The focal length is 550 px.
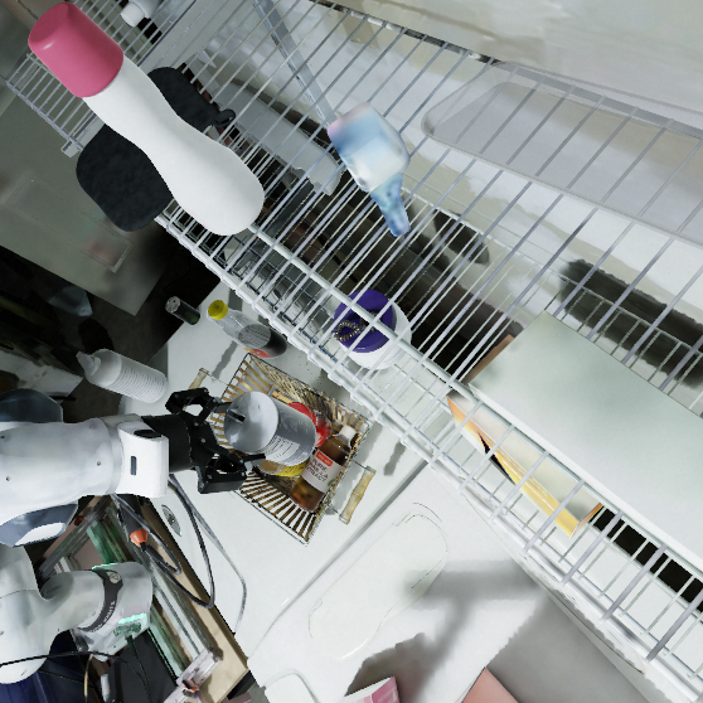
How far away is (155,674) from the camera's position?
1226 mm

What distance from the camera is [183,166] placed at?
1.383ft

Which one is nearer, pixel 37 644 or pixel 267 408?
pixel 267 408

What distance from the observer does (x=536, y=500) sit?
0.655m

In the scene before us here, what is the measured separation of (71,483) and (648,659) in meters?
0.506

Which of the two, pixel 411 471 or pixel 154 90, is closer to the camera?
pixel 154 90

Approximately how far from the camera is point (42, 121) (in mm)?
1733

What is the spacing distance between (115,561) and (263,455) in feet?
2.849

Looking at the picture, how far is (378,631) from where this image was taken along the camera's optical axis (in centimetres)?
101.0

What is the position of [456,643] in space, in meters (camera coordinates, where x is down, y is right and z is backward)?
(0.482, 0.166, -0.966)

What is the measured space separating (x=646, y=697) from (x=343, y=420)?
63.7cm

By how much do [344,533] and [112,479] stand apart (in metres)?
0.594

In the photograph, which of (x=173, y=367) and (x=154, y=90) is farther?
(x=173, y=367)

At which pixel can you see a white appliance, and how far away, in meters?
(365, 610), 1.025 meters

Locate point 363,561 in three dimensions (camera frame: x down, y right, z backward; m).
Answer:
(0.386, 0.013, -1.052)

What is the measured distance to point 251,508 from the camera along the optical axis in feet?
3.827

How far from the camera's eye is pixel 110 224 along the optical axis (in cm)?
212.2

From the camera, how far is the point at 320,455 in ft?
3.544
